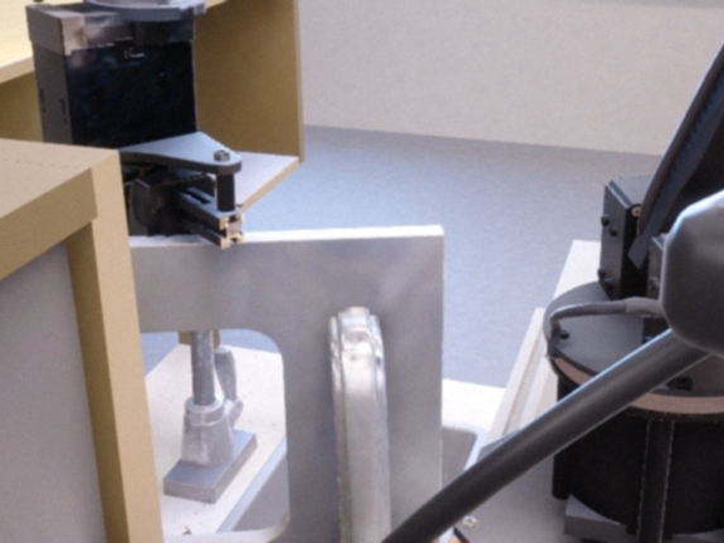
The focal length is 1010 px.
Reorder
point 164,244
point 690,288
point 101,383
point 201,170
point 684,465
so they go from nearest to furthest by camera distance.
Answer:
point 690,288 < point 101,383 < point 201,170 < point 164,244 < point 684,465

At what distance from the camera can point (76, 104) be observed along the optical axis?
320mm

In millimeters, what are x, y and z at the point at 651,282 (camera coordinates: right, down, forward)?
(104, 4, 358)

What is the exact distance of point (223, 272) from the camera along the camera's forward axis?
35.1cm

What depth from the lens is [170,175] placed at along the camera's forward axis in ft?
1.145

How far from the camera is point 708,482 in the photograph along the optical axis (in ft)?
1.238

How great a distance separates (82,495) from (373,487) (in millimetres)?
125

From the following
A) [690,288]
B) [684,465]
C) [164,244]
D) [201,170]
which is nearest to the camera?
[690,288]

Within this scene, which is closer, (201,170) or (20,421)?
(20,421)

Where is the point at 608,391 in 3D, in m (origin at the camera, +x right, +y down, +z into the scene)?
(0.053, 0.026, 0.214)

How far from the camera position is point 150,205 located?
34.5 centimetres

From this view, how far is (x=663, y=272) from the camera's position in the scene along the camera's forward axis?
0.187 metres

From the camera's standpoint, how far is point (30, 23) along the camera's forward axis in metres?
0.326

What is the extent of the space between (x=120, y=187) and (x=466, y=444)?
0.758 metres

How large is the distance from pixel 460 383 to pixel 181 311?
70.8 centimetres

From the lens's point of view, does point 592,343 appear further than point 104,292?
Yes

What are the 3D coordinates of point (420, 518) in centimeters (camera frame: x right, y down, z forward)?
(1.4, 6.0, 24.6)

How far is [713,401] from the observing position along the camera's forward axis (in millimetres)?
357

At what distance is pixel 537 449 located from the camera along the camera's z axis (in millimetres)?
223

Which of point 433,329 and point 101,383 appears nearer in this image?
point 101,383

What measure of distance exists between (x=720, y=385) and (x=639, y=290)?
0.218 ft

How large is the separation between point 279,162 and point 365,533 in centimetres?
64.5

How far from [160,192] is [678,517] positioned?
0.228 m
